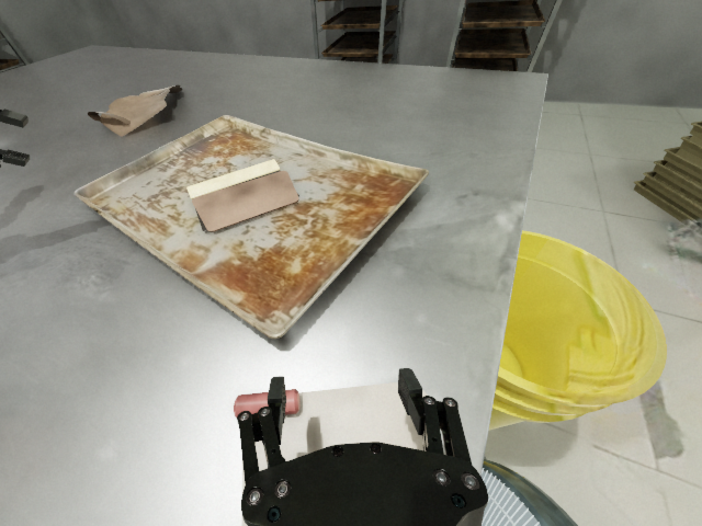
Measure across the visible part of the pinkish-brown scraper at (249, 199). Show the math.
Actual size: about 14.4 cm
Endpoints: (199, 216), (292, 185)
Size in the image = sqrt((292 - 199)^2 + (216 - 185)^2) = 98 px
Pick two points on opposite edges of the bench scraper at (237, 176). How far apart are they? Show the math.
Actual size: about 14.9 cm
Endpoints: (188, 192), (278, 164)
Size in the image = sqrt((278 - 188)^2 + (192 - 164)^2) = 94 px
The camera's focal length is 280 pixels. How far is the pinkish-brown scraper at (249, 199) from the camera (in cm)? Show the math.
Depth = focal length * actual size / size in the image = 280 * 14.4 / 98 = 41.1 cm
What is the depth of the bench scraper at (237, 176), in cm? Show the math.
Depth = focal length * actual size / size in the image = 280 * 14.9 / 94 = 44.4 cm
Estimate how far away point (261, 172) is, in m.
0.455
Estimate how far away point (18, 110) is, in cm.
81.0
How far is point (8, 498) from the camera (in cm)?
21.1
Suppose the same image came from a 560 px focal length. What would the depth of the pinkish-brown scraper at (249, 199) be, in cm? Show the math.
Depth = focal length * actual size / size in the image = 560 * 14.4 / 98 = 82.3 cm
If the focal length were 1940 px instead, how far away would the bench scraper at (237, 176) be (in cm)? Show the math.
Depth = focal length * actual size / size in the image = 1940 * 14.9 / 94 = 307.5 cm
